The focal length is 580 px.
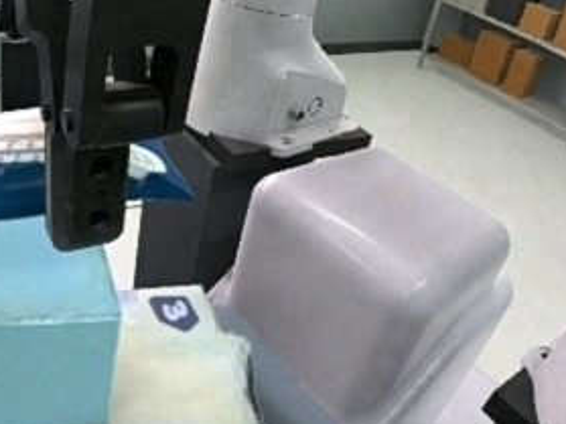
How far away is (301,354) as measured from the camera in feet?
1.751

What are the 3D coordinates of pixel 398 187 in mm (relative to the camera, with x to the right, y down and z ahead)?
(115, -24, 564)

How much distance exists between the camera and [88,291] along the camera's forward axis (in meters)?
0.184

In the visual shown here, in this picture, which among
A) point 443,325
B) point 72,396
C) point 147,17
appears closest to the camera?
point 147,17

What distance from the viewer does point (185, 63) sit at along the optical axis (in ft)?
0.365

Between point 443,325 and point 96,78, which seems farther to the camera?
point 443,325

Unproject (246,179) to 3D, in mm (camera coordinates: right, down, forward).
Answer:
(-39, -35, 618)

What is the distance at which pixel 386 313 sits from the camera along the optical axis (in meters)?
0.448

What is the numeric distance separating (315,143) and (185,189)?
462mm

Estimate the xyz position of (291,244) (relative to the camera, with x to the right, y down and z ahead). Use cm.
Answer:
(0.7, 2.9, 50.6)

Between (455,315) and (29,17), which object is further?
(455,315)

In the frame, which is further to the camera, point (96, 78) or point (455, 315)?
point (455, 315)

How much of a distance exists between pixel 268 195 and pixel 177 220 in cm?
18.2

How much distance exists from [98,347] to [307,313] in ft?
1.125

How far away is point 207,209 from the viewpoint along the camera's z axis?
0.609 m

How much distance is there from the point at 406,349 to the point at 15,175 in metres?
0.382

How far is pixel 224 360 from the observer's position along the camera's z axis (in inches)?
10.29

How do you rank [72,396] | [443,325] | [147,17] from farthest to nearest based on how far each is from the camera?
[443,325] → [72,396] → [147,17]

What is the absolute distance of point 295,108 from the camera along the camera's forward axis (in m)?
0.603

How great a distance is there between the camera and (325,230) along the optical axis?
0.486 metres

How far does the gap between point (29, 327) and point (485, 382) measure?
88.6 cm

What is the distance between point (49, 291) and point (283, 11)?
16.91 inches

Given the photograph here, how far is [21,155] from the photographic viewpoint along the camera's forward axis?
0.158 metres
